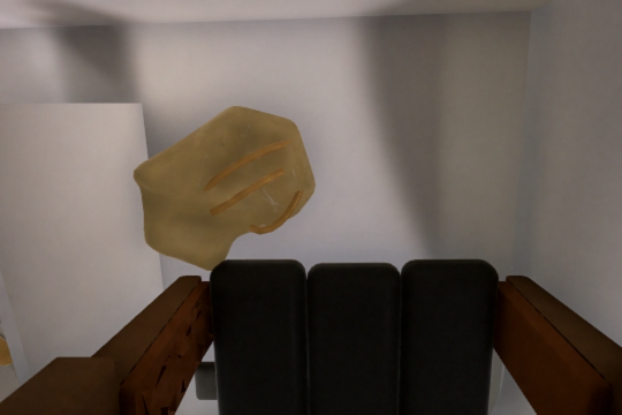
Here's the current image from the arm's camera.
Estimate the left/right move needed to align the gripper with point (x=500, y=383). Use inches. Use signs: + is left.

-1.3

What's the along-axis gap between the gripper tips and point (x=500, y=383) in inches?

0.3

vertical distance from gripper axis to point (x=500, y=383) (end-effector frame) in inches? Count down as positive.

+0.9

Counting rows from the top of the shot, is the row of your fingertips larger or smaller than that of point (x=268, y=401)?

smaller

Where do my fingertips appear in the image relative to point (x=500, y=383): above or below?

above

